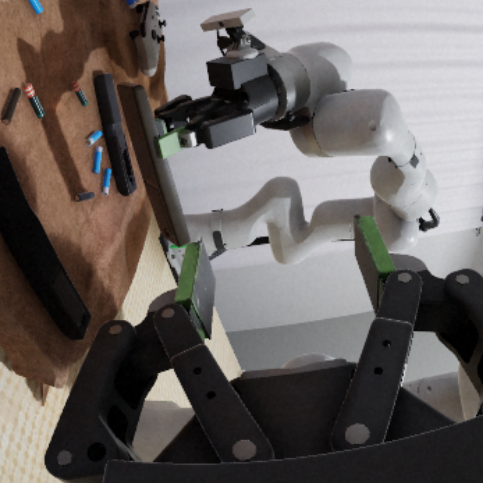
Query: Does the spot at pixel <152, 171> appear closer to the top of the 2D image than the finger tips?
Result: Yes.
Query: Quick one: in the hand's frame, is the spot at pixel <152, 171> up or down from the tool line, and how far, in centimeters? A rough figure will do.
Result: The up/down offset of the spot at pixel <152, 171> from the tool axis, in the gripper frame, is 7 centimeters down.
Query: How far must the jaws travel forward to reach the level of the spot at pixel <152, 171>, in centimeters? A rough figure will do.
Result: 22 centimeters forward.
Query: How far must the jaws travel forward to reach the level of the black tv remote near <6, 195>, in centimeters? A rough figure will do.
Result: 13 centimeters forward.
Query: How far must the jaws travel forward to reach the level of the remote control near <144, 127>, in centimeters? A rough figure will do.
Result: 21 centimeters forward.
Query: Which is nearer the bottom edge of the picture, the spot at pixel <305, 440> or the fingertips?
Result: The spot at pixel <305, 440> is closer to the bottom edge than the fingertips.
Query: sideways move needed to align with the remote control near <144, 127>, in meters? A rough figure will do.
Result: That's 0.12 meters to the left.
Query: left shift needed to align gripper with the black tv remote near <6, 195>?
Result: Yes.
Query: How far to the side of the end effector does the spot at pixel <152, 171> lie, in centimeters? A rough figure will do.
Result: 12 centimeters to the left.
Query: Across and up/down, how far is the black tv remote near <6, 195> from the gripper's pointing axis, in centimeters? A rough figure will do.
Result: It's 25 centimeters to the left and 4 centimeters down in the gripper's frame.
